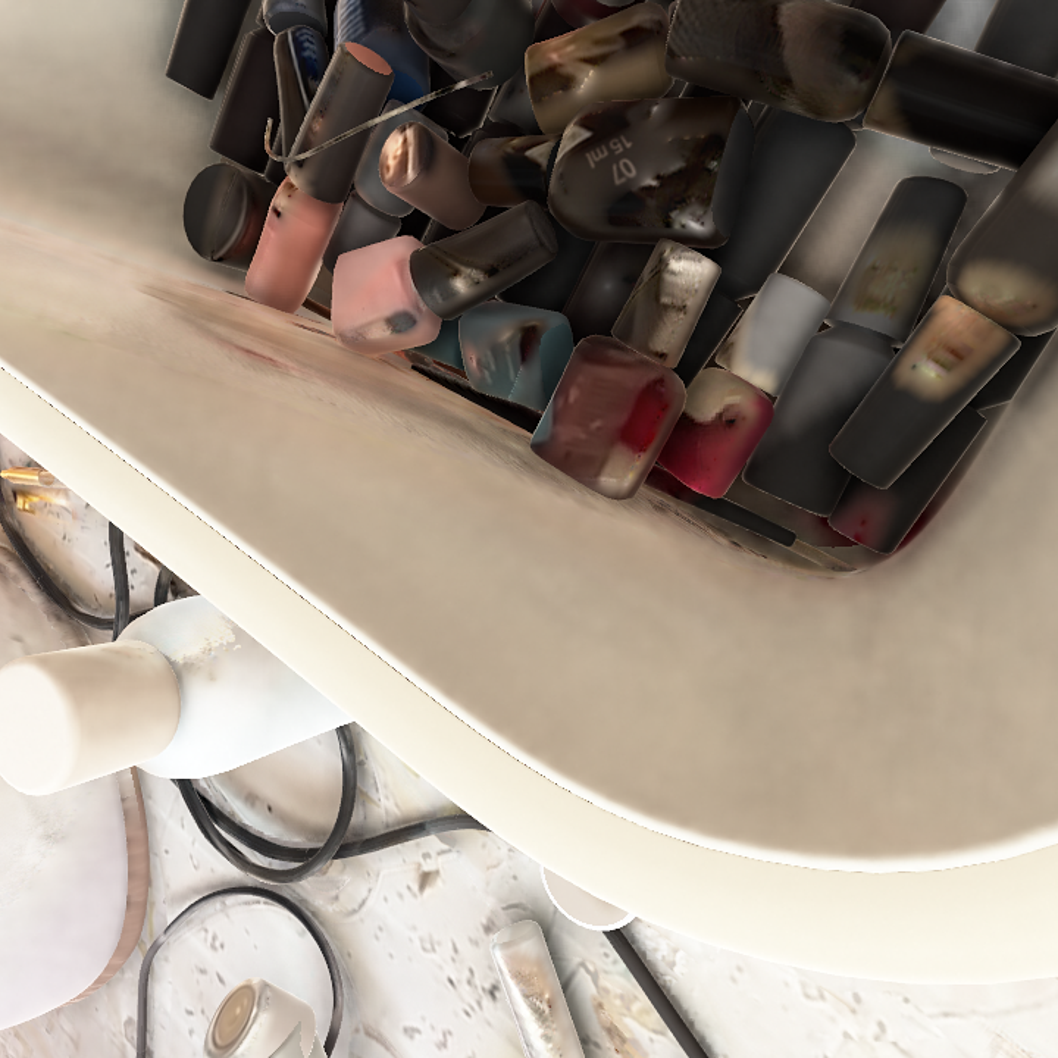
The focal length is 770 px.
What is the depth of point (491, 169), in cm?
19.2
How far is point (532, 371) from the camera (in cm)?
19.4
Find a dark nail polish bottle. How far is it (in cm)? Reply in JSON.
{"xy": [629, 149], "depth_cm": 17.1}
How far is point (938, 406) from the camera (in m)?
0.150
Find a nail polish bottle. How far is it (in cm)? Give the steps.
Position in the image: (1054, 229)
Edge pixels: (956, 249), (1048, 331)
Size in pixels = √((1048 - 956)² + (331 - 249)²) = 123 px
Real size ≈ 2.3 cm
Distance = focal length · real size / size in pixels = 770 · 2.3 / 123 = 14.4 cm
